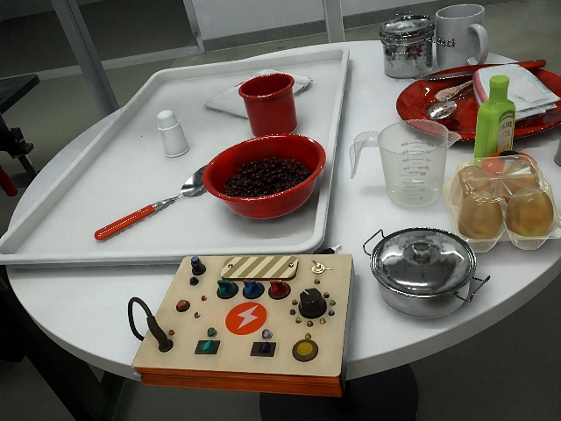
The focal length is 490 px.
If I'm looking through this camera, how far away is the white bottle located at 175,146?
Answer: approx. 809 millimeters
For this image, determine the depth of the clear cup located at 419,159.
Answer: approx. 545 millimeters
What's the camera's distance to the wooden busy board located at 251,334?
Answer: approx. 451 millimeters
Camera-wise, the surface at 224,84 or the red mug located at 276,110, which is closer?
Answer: the red mug located at 276,110
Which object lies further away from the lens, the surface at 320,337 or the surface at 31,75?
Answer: the surface at 31,75
